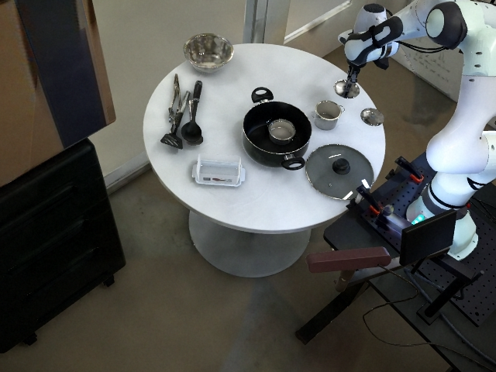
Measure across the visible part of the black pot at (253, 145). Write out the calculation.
Real size ≈ 24.9 cm
Opposite edges: (242, 122), (310, 136)
Apparent size = √((310 − 242)² + (136 − 122)²) = 69 px
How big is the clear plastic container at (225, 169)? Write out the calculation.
Real size ≈ 15.0 cm
Opposite edges: (197, 167), (240, 170)
Apparent size = √((240 − 197)² + (170 − 167)²) = 43 px
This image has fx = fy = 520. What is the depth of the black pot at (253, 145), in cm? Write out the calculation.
Depth = focal length × real size / apparent size = 520 × 24.9 / 69 = 187.7 cm
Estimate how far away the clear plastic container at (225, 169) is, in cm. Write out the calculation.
Depth = focal length × real size / apparent size = 520 × 15.0 / 43 = 181.4 cm
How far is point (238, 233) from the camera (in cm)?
249.1
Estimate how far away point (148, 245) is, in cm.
245.3
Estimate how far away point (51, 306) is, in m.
2.075
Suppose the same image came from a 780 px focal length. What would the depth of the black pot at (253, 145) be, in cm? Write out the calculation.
Depth = focal length × real size / apparent size = 780 × 24.9 / 69 = 281.5 cm
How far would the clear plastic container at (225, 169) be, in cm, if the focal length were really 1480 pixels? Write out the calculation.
Depth = focal length × real size / apparent size = 1480 × 15.0 / 43 = 516.3 cm
